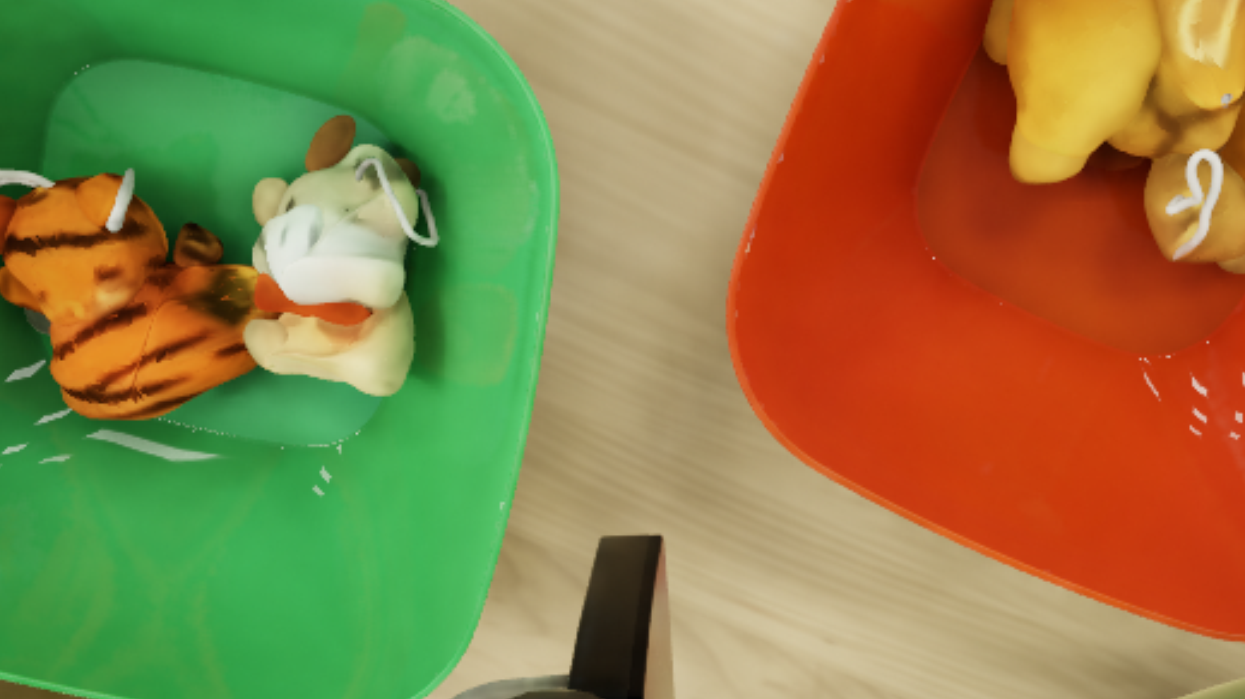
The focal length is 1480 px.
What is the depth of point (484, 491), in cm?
39.0
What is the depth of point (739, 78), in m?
0.409
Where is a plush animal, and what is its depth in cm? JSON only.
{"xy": [1210, 217], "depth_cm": 37.5}
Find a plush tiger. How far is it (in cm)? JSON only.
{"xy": [176, 330], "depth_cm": 39.9}
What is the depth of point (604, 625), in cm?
13.6
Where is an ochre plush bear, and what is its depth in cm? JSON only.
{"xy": [1140, 49], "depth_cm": 36.4}
